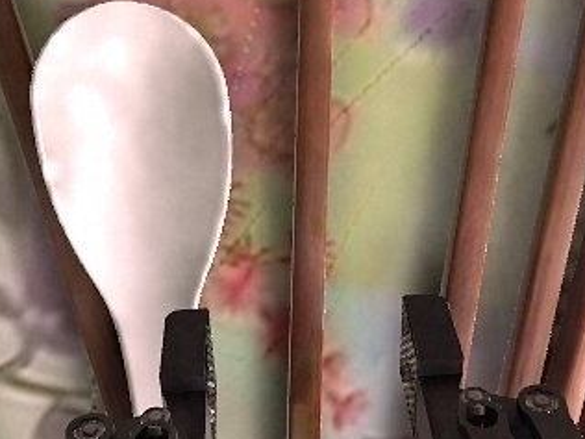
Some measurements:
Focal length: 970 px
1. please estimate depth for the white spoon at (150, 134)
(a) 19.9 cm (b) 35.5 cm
a
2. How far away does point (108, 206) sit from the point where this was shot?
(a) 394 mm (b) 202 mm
b
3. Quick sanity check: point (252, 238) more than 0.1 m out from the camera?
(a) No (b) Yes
b
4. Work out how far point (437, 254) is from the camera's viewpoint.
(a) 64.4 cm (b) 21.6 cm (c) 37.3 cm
b
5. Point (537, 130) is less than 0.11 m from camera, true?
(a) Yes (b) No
b
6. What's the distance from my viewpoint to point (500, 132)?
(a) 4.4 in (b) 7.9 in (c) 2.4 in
b
